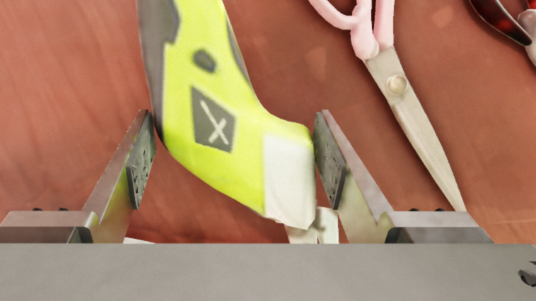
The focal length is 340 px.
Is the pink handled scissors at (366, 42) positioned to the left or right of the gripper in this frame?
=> Right
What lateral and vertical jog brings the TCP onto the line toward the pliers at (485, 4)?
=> Right by 6.1 in, up by 2.0 in
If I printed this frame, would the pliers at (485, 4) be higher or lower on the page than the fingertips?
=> Higher
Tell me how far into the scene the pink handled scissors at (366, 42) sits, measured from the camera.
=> Approx. 8.3 in
